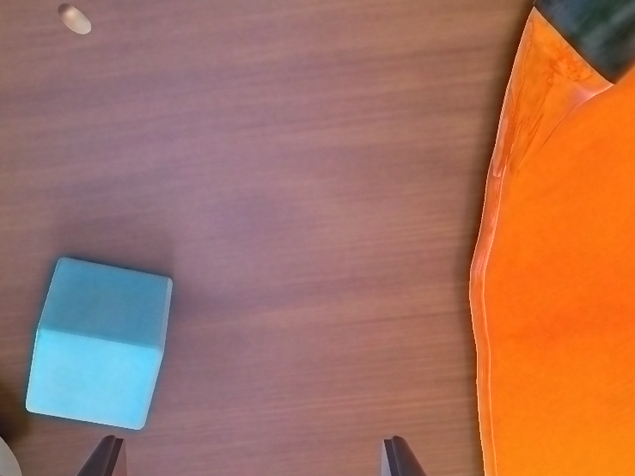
Estimate the distance between the fingertips and the blue cube. [cm]
Answer:
about 6.4 centimeters
Compute the distance between the fingertips and point column 297, row 314. [cm]
Answer:
about 7.6 centimeters
how much do we translate the arm in the plane at right angles to the fingers to target point column 146, row 131
[cm]
Answer:
left 2.2 centimeters, up 3.6 centimeters
what's the side-to-side gap from the fingers to point column 279, row 466
[cm]
Answer:
right 0.3 centimeters
